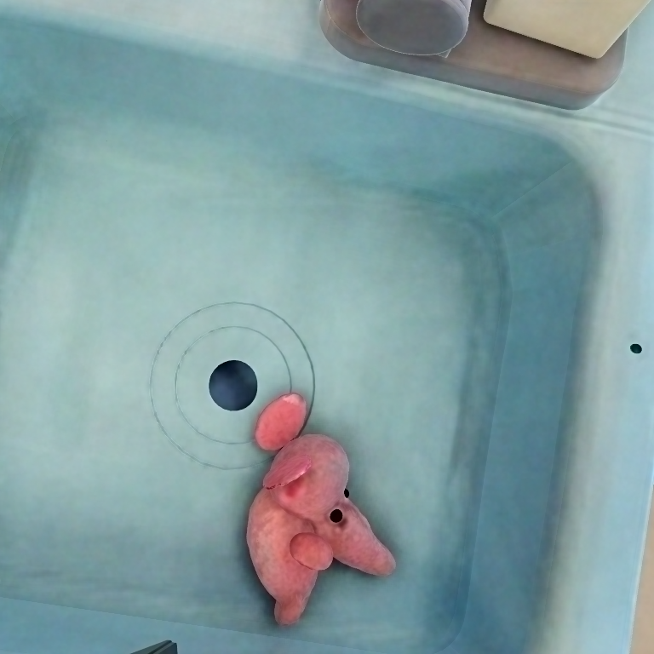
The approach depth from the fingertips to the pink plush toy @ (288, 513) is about 5.4 cm.
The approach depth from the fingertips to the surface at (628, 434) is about 4.5 cm.
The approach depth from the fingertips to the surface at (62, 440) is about 6.9 cm.
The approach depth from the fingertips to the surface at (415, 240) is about 11.8 cm.
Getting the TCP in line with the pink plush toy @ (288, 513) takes 1.5 cm left and 0.1 cm up.
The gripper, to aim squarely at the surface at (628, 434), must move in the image up.
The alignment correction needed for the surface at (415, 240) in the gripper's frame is 3.0 cm right and 7.8 cm up.
